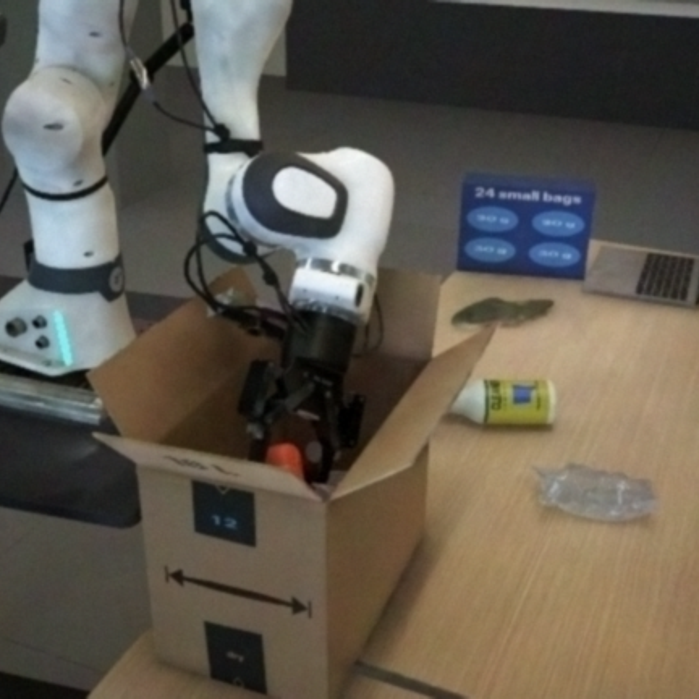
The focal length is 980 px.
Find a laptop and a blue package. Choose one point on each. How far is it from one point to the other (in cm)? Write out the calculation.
Laptop: at (656, 274), depth ≈ 211.9 cm
Blue package: at (513, 235), depth ≈ 209.8 cm
Difference in the image plane ≈ 32.3 cm
Depth difference = 211.9 - 209.8 = 2.1 cm
Distance = √(difference in the image plane² + depth difference²) = √(32.3² + 2.1²) = 32.4 cm
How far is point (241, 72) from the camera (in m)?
1.057
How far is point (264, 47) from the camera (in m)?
1.038
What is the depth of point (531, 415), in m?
1.534
